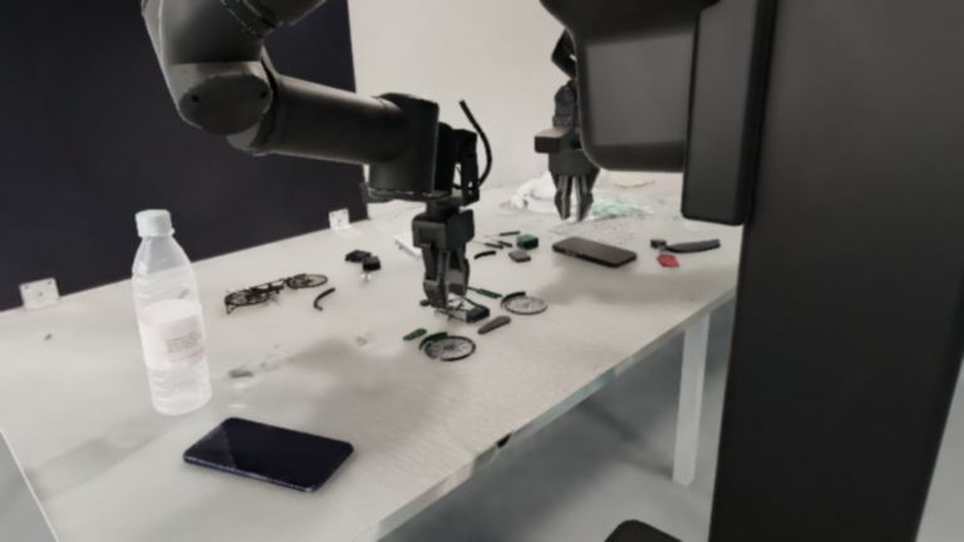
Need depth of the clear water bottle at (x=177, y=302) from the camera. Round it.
0.65 m
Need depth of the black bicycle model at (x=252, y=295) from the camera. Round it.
0.99 m
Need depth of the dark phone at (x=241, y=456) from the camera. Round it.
0.61 m
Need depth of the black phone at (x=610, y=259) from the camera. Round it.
1.10 m
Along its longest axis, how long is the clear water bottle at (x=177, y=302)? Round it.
0.20 m
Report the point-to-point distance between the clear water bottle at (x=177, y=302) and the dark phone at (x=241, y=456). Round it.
0.18 m
